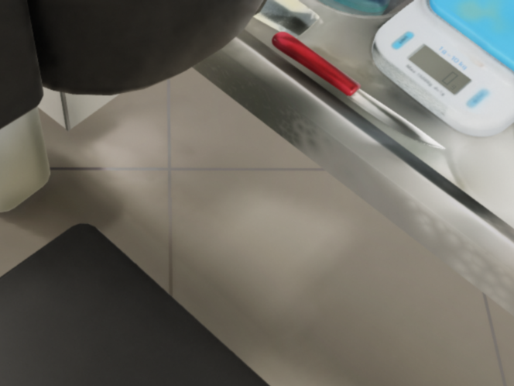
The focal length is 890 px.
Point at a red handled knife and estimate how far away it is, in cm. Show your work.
Position in the image: (354, 92)
Edge pixels: (274, 34), (434, 147)
Span in pixels = sqrt((434 - 274)^2 + (147 - 34)^2) = 196 px
Actual span ≈ 17.4 cm
Distance = focal length * actual span / span in pixels = 890 * 17.4 / 196 = 79.0 cm
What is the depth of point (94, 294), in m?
1.21
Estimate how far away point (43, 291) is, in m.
1.20
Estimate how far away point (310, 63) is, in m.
0.77
